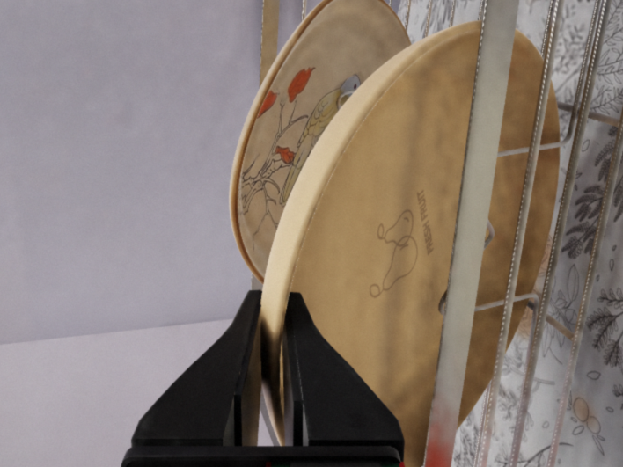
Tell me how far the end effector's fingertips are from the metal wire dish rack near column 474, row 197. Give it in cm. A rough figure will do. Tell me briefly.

It measures 9 centimetres.

